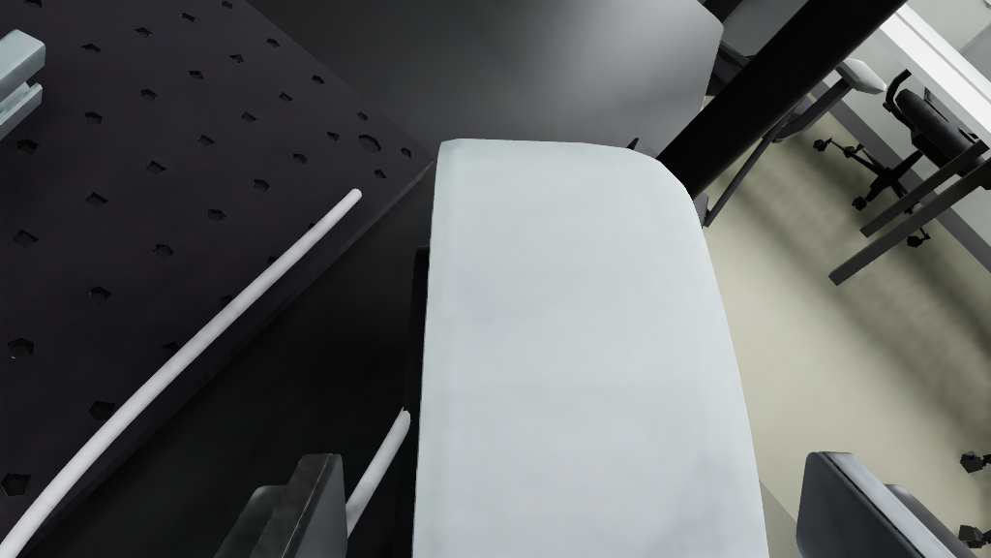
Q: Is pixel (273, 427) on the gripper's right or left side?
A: Left
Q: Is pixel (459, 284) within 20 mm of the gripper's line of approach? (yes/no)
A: No
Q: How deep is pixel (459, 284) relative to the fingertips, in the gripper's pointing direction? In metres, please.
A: Around 0.033 m
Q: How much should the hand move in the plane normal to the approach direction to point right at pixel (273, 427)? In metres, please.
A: 0.083 m to the left, 0.030 m down
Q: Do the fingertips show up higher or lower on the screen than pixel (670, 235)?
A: Lower
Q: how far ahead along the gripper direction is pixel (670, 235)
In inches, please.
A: Around 1.8 in
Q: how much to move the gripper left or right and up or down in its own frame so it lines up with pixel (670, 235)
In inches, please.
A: 1.2 in to the right, 1.4 in up
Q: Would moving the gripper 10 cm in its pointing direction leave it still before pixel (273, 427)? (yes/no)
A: No
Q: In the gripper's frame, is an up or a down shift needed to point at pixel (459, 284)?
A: Up
